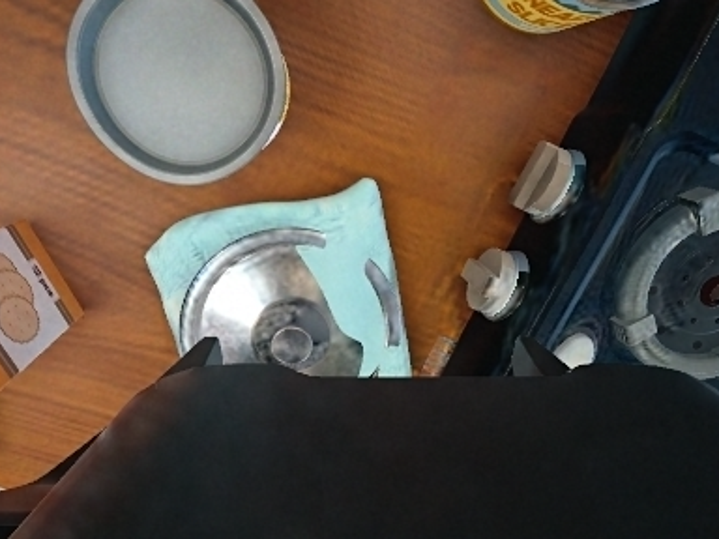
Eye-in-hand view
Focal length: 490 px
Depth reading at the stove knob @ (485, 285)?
0.211 m.
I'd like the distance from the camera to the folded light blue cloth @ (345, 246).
0.213 m.
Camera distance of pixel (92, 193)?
0.213 m.
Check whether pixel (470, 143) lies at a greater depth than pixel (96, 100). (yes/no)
Yes.
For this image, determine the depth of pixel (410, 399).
0.029 m.
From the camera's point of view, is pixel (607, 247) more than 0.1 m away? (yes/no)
Yes.
